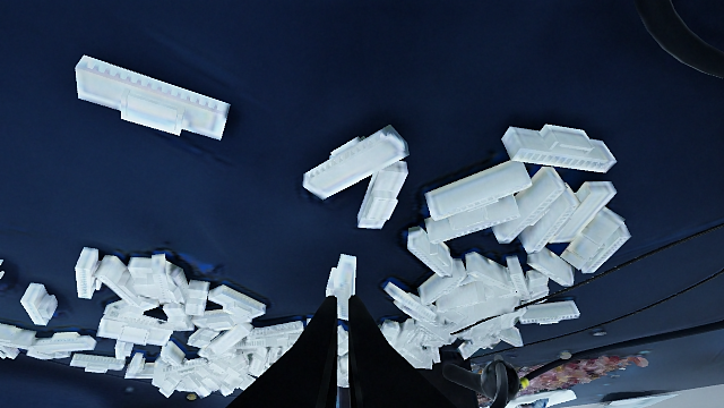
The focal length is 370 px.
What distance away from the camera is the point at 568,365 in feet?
1.031

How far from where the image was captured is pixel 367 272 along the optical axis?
0.535ft

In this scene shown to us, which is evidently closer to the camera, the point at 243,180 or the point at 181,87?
the point at 181,87

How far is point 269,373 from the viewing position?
6.5 centimetres

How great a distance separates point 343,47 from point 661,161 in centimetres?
10.2

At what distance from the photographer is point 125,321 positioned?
6.61 inches

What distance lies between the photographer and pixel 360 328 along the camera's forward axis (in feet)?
0.279

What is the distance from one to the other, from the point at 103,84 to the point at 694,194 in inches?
6.88

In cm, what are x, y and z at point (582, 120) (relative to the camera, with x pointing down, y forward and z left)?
(-2.2, 9.7, -5.8)

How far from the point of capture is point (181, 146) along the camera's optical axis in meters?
0.098

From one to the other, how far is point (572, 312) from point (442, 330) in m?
0.067

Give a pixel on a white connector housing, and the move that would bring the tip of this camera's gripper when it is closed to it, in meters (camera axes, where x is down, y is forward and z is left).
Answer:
[341,278], offset (-0.013, -0.015, 0.000)

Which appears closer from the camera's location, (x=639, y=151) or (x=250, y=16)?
(x=250, y=16)

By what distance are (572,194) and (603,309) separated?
0.145m

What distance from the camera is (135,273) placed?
0.143m

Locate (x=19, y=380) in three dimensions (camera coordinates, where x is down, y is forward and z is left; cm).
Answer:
(11.6, 24.4, 22.5)

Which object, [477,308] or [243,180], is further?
[477,308]

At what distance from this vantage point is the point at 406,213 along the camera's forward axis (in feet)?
0.419
